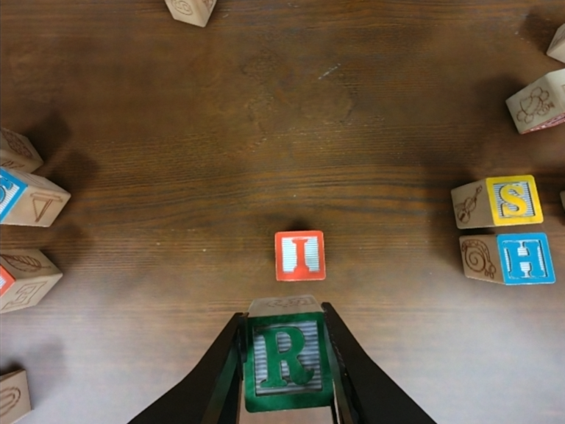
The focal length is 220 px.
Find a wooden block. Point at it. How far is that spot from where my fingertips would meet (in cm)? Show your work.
Where the fingertips would meet: pixel (282, 323), depth ≈ 9.1 cm
Wooden block: pixel (512, 192), depth ≈ 13.7 cm
Forward = object depth − fingertip depth = 13.7 − 9.1 = 4.6 cm
Right of the fingertips ≈ 14.3 cm
Down from the fingertips ≈ -5.8 cm
Distance = √(forward² + right² + down²) = √(4.6² + 14.3² + (-5.8)²) = 16.1 cm
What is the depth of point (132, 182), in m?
0.174
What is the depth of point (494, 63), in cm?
18.2
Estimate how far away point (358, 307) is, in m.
0.158
